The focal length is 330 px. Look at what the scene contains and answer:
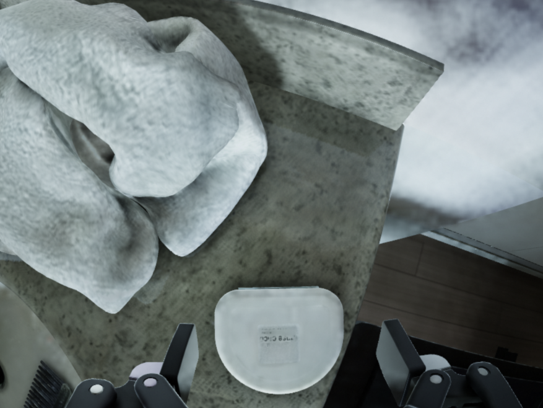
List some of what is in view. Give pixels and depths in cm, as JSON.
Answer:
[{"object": "white dental case", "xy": [266, 352], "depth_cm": 18.3}, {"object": "grey white towel", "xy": [54, 110], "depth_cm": 15.8}]

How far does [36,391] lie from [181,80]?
0.437 meters

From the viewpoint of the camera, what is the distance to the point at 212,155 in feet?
0.610

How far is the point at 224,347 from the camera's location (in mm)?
183

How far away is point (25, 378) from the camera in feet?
1.039

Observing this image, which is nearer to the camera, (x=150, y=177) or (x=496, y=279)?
(x=150, y=177)

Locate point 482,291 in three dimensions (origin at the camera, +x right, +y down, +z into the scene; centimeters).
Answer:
(79.3, 33.2, 102.8)

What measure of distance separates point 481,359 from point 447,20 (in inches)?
14.93

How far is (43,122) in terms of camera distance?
0.456ft

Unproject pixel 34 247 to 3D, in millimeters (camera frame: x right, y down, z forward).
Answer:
(-137, 27, 154)

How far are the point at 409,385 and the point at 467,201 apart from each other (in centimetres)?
29.6

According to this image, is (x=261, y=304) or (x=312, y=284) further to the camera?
(x=312, y=284)

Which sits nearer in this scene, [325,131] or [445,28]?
[445,28]

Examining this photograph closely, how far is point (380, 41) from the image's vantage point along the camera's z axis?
16.6 centimetres

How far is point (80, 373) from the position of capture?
197mm

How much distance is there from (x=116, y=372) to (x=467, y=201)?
0.386 m

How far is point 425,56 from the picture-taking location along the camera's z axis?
0.165 metres

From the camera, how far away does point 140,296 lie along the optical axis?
8.33 inches
